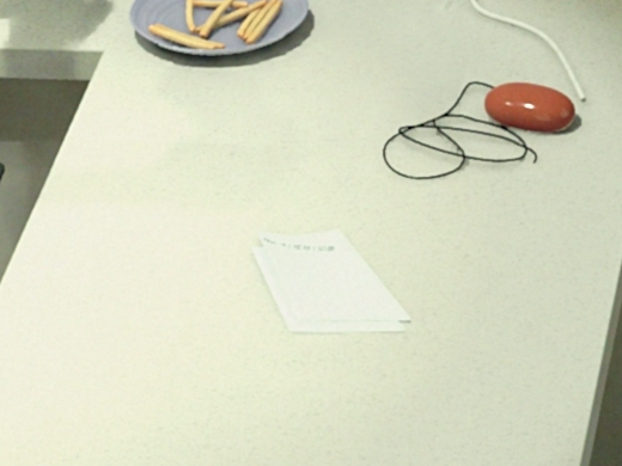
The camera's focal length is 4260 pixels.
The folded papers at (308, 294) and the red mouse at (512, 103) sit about 0.39 m from each other.
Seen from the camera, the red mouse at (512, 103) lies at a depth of 4.41 m.
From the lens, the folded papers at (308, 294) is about 4.14 m away.
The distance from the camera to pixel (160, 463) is 3.91 m.
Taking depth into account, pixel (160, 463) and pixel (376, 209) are 0.50 m apart.
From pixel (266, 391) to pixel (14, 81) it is 0.81 m.
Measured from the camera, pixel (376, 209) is 4.29 m away.
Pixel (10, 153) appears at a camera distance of 4.74 m.
